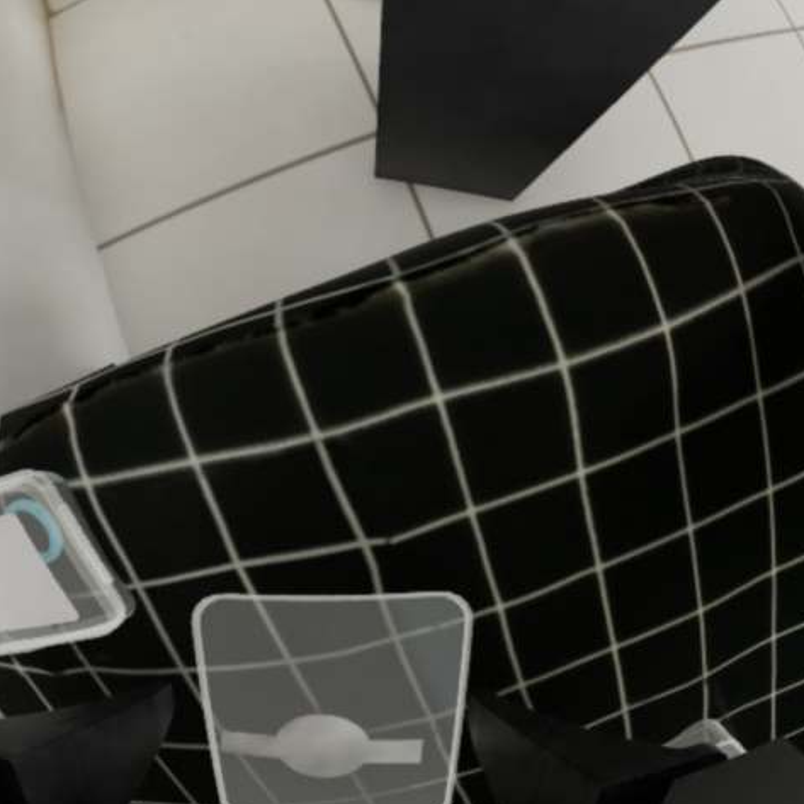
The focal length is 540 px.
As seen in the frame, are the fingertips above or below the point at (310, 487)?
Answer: below
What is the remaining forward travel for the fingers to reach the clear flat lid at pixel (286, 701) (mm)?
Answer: ~13 millimetres
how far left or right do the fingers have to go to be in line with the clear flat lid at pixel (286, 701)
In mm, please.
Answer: left 11 millimetres
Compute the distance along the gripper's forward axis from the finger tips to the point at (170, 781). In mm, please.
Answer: ~17 millimetres
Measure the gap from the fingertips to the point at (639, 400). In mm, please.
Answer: ~126 millimetres
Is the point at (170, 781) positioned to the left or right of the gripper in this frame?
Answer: left
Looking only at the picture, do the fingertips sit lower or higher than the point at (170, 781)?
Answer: higher
